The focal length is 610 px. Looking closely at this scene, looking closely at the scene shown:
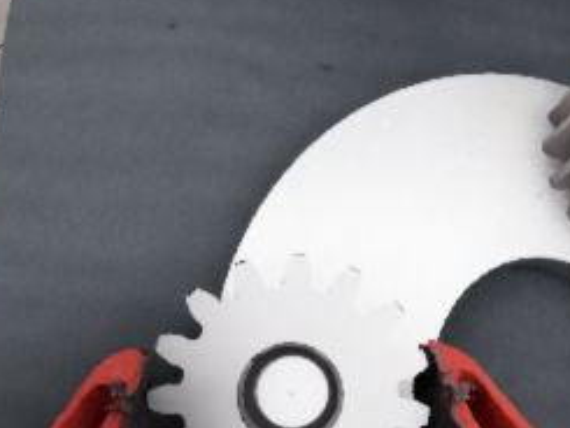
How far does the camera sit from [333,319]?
3.44 inches

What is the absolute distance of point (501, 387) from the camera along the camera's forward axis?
120 millimetres

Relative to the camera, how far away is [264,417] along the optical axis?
0.09m

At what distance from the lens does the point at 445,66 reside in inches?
5.58

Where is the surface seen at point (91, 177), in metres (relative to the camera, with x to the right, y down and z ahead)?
(-0.043, -0.008, 0.130)

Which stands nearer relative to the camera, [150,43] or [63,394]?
[63,394]

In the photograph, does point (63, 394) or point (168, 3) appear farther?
point (168, 3)

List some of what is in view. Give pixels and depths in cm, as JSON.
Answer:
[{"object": "metal gear", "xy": [217, 364], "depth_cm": 8.5}]

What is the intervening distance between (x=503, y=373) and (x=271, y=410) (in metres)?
0.06

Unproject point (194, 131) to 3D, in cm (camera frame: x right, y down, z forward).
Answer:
(-2.0, -1.9, 13.4)

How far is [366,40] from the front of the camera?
0.468ft

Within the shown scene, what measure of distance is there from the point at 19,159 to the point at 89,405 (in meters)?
0.07

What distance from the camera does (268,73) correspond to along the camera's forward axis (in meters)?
0.14

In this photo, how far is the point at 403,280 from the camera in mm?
118

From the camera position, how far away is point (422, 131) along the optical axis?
0.418 ft

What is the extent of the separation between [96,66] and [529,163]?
4.01 inches

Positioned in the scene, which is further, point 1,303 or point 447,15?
point 447,15

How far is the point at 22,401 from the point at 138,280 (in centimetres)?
3.6
